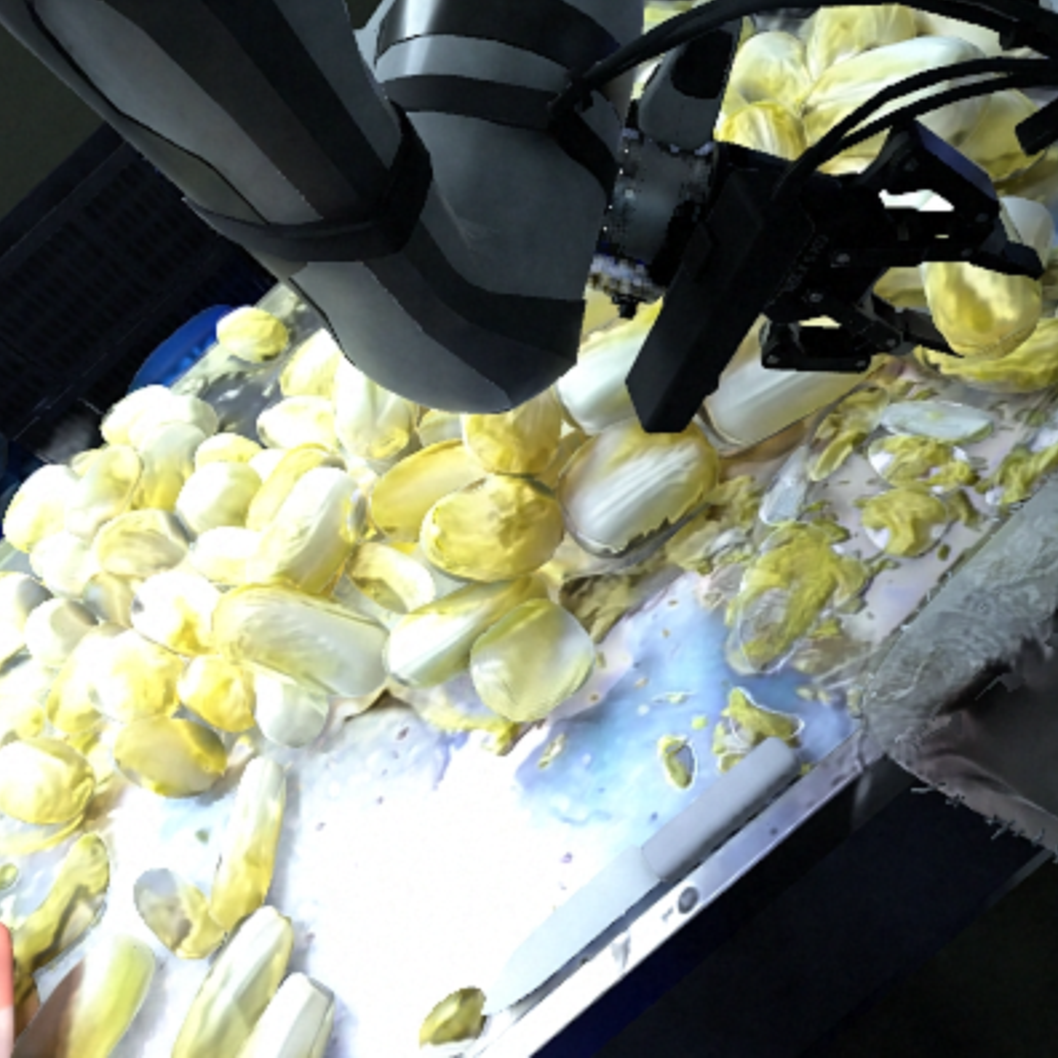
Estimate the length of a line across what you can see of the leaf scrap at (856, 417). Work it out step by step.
Real span ≈ 7.7 cm
Endpoints: (807, 467), (884, 390)
Apparent span = √((884 - 807)² + (467 - 390)²) = 109 px
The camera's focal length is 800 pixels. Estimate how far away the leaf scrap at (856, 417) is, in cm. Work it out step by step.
Depth = focal length × real span / apparent span = 800 × 7.7 / 109 = 56.5 cm
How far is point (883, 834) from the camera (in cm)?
94.0
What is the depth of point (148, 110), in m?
0.168
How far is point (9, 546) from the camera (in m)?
1.282
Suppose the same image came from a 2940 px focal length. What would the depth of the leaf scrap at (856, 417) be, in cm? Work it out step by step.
Depth = focal length × real span / apparent span = 2940 × 7.7 / 109 = 207.7 cm
